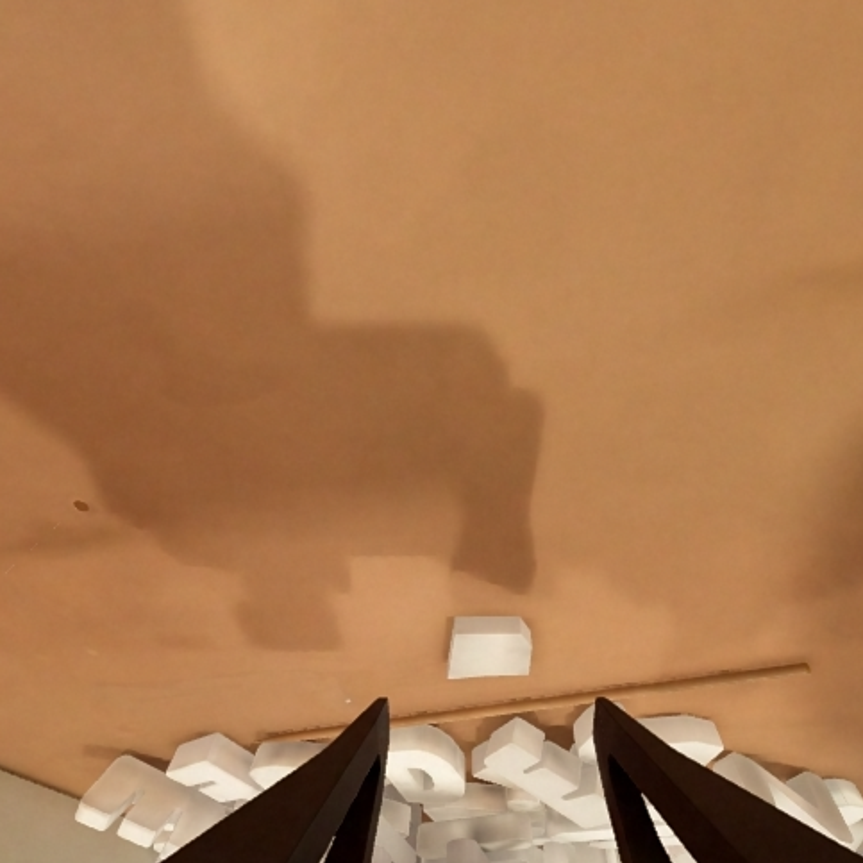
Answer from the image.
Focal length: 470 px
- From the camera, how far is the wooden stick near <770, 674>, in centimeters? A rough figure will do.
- 19cm
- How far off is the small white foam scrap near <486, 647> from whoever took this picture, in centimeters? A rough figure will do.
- 17cm
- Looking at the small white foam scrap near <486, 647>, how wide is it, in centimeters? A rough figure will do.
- 3cm
